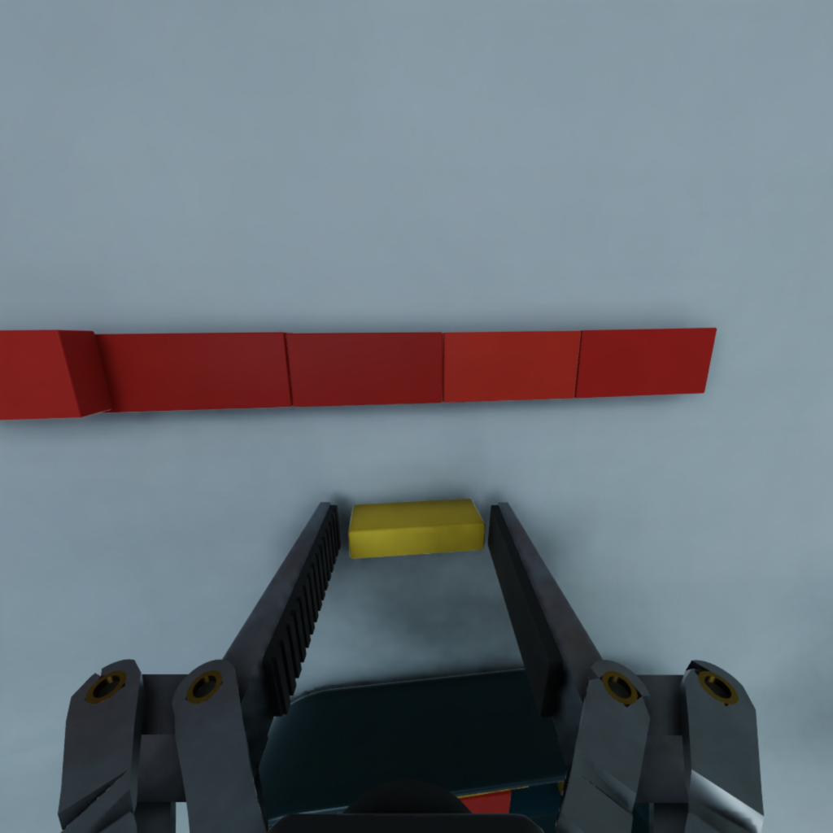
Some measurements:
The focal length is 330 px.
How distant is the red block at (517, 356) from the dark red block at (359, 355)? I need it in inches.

2.4 inches

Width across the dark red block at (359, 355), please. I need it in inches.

1.1 inches

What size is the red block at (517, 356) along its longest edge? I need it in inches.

2.2 inches

